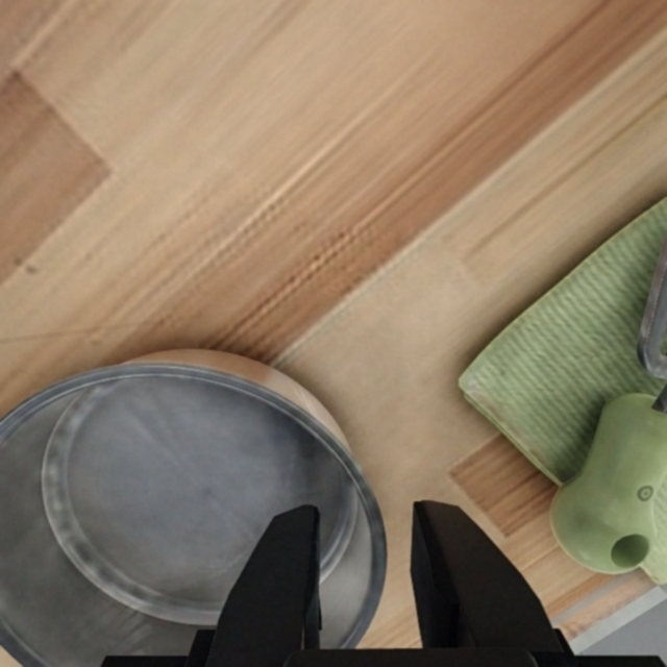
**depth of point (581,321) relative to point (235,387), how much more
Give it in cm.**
2.3 centimeters

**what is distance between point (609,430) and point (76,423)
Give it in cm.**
14.1 centimeters

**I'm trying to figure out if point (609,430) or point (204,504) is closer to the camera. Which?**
Point (609,430)

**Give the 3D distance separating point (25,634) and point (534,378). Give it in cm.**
14.5 centimeters

